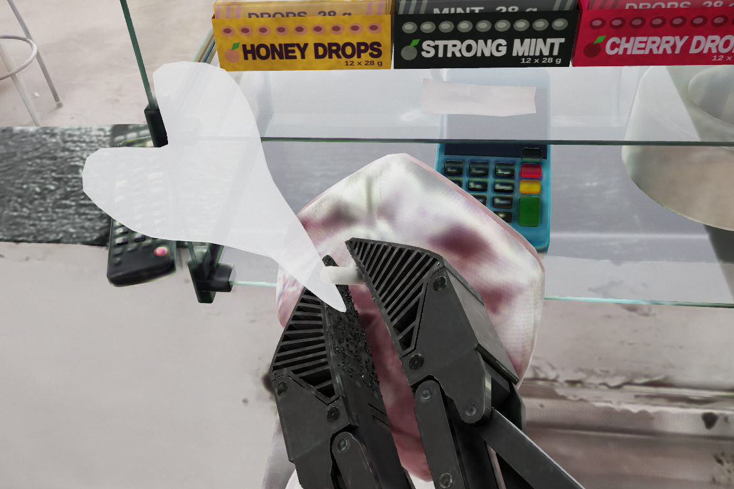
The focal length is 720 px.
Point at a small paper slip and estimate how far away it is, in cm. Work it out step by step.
Position in the image: (462, 98)
Edge pixels: (421, 95), (534, 99)
Apparent size = √((534 - 421)² + (99 - 95)²) = 113 px
Actual size ≈ 6.0 cm
Depth = focal length · actual size / apparent size = 720 · 6.0 / 113 = 38.2 cm
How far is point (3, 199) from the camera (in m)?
0.573
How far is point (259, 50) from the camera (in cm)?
42.5
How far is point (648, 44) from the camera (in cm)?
39.4
